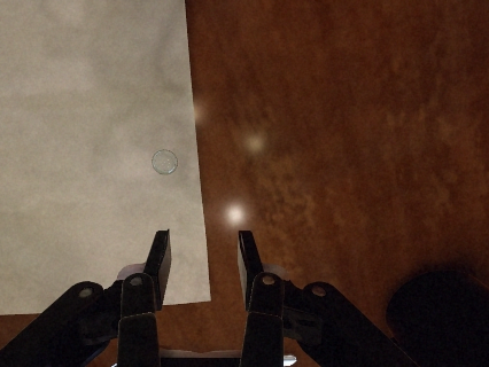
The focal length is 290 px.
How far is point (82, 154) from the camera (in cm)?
19.5
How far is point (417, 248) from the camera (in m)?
0.226
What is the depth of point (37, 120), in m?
0.187
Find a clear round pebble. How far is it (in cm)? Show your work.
Pixel: (167, 159)
Edge pixels: (151, 161), (177, 161)
Apparent size = 177 - 151 = 26 px
Physical size ≈ 1.8 cm
Distance = focal length · physical size / apparent size = 290 · 1.8 / 26 = 20.1 cm
